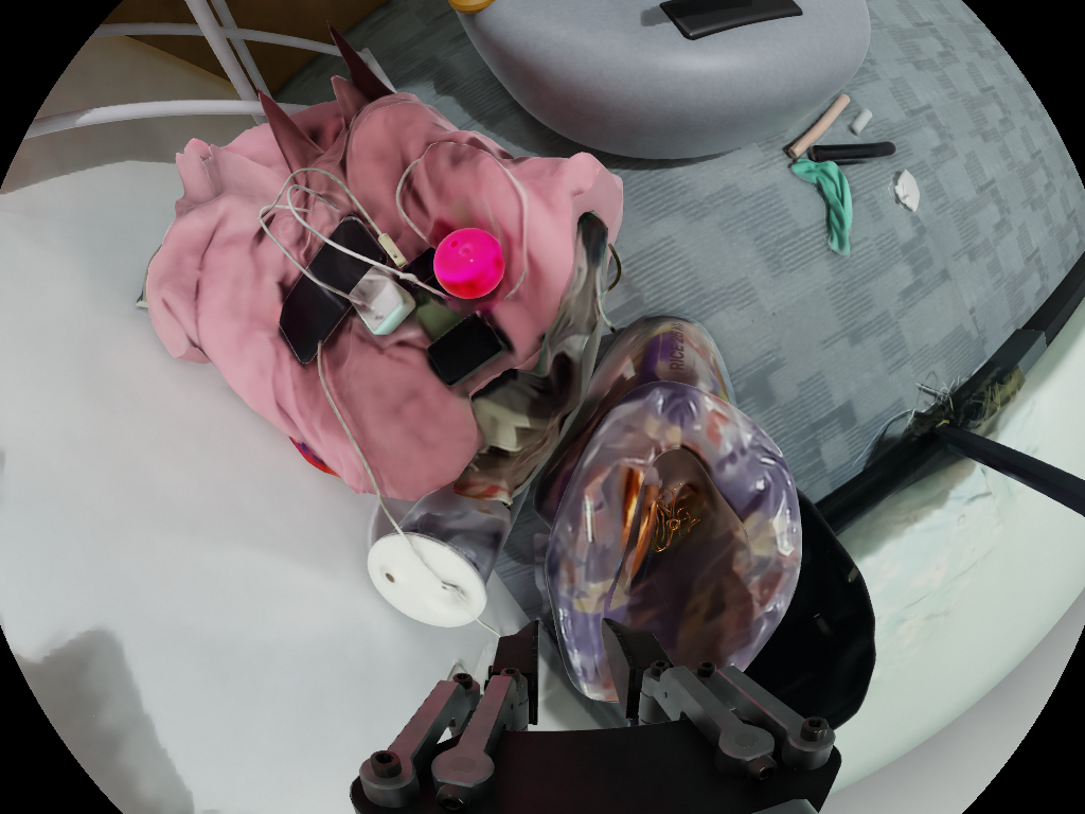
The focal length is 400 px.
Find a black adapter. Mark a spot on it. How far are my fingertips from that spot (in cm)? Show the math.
Where the fingertips would meet: pixel (570, 625), depth ≈ 15.7 cm
Black adapter: pixel (479, 340), depth ≈ 31.1 cm
Forward = object depth − fingertip depth = 31.1 − 15.7 = 15.4 cm
Right of the fingertips ≈ -6.2 cm
Down from the fingertips ≈ -14.7 cm
Total distance = √(forward² + right² + down²) = √(15.4² + (-6.2)² + (-14.7)²) = 22.2 cm
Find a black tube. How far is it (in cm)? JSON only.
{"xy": [857, 153], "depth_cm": 44.0}
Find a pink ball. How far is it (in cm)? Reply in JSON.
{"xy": [478, 259], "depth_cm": 26.7}
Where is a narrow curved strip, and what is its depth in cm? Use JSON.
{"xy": [648, 529], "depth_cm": 46.3}
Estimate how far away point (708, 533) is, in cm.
47.0
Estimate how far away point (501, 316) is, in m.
0.308
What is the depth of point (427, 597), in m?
0.393
